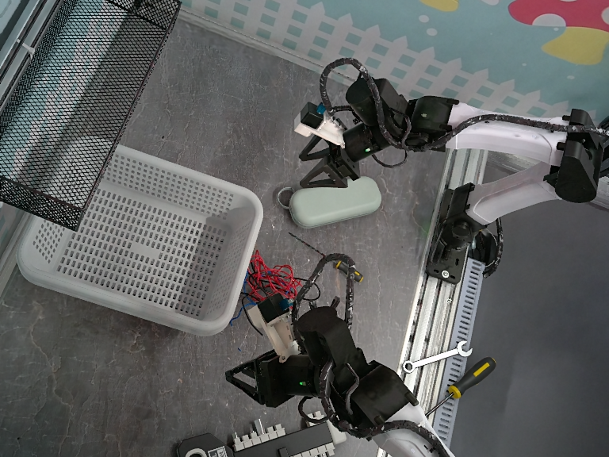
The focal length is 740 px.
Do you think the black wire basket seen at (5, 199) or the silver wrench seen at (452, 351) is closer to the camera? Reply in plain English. Between the black wire basket seen at (5, 199) and the silver wrench seen at (452, 351), the one more in the foreground is the black wire basket.
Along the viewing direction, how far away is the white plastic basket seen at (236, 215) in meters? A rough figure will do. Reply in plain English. Along the camera's viewing axis, the white plastic basket seen at (236, 215) is 1.3 m out.
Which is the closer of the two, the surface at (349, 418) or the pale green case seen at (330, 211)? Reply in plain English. For the surface at (349, 418) versus the pale green case seen at (330, 211), closer to the camera is the surface at (349, 418).
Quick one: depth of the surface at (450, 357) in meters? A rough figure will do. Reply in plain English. The z-distance from the camera to the surface at (450, 357) is 1.4 m.
